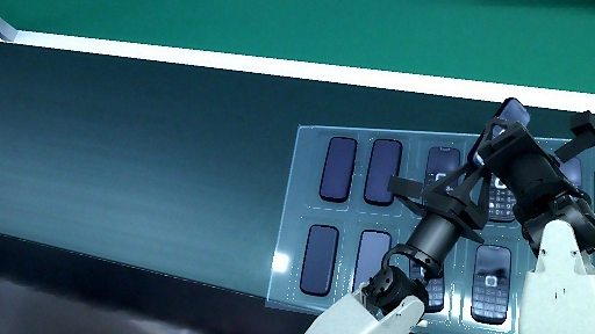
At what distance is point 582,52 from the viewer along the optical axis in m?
0.97

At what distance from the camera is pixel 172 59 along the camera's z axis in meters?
1.21

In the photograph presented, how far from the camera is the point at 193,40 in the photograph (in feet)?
3.97

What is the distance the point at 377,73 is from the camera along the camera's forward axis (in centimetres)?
106.1

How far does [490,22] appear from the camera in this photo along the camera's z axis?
1033 mm

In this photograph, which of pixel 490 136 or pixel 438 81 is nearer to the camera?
pixel 490 136

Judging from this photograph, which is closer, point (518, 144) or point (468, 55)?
point (518, 144)

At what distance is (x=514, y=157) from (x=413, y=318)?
0.807 feet

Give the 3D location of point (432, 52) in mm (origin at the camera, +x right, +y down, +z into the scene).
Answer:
(250, -211, 1045)

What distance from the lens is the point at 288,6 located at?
117.0 cm

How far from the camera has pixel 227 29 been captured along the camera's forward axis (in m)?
1.19

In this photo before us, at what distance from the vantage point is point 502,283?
0.86 meters

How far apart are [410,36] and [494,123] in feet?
1.10

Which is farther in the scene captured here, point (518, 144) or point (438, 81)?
point (438, 81)

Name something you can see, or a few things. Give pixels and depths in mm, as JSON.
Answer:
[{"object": "black phone", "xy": [487, 259], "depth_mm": 879}]

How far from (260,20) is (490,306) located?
0.71 metres

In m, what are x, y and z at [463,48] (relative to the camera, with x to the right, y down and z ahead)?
(0.302, -0.217, 1.031)

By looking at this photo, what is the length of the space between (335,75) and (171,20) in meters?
0.41
